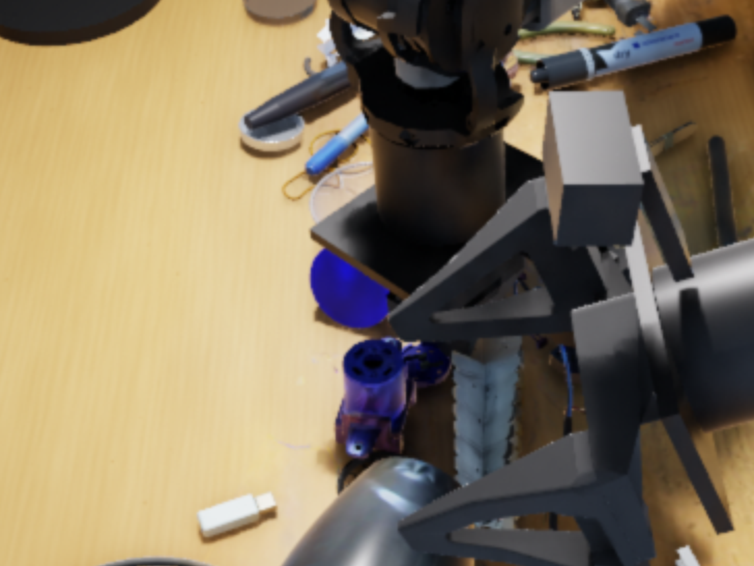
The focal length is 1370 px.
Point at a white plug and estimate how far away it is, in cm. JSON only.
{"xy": [237, 515], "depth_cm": 63.0}
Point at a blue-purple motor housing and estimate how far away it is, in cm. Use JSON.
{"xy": [378, 361], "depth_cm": 65.7}
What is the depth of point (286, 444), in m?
0.666
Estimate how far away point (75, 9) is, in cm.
93.1
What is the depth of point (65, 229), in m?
0.794
